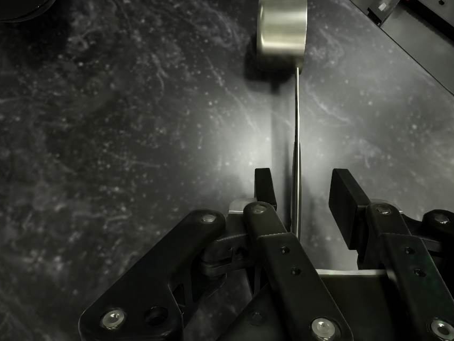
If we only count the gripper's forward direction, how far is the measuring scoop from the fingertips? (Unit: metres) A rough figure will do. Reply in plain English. It's 0.03 m.
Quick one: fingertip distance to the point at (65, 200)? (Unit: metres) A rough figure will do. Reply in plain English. Looks like 0.13 m.
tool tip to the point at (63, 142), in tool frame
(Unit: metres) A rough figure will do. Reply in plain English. Roughly 0.13 m left, 0.01 m up and 0.03 m forward.
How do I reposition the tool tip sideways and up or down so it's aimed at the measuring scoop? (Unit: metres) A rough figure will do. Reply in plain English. Move 0.01 m left and 0.06 m up.
